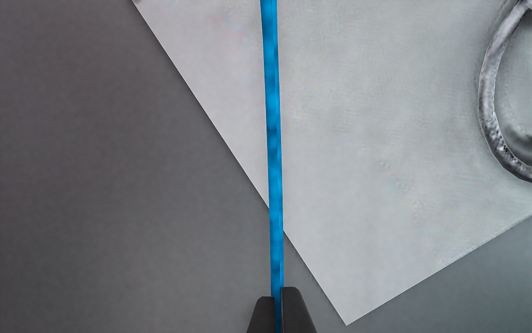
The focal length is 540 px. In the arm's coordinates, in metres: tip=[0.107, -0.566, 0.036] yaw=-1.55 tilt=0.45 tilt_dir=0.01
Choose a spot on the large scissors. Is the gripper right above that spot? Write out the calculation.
Large scissors: at (485, 101)
Going straight down, the gripper lands at: (272, 231)
Error right in the image ≈ 0.053 m
Error up in the image ≈ 0.039 m
Image right, in the arm's axes = (cos(yaw), sin(yaw)) = (cos(-1.55), sin(-1.55)) = (0.021, -1.000)
Image up, in the arm's axes = (-sin(yaw), cos(yaw)) = (1.000, 0.021)
Move = error right × image right + error up × image up = 0.053 × (0.021, -1.000) + 0.039 × (1.000, 0.021) = (0.040, -0.052) m
Target = tip + move = (0.107, -0.566) + (0.040, -0.052) = (0.147, -0.618) m
Distance to move = √(0.040² + (-0.052)²) = 0.066 m
Lined up (within 0.02 m)? 0.066 ≥ 0.02, so no
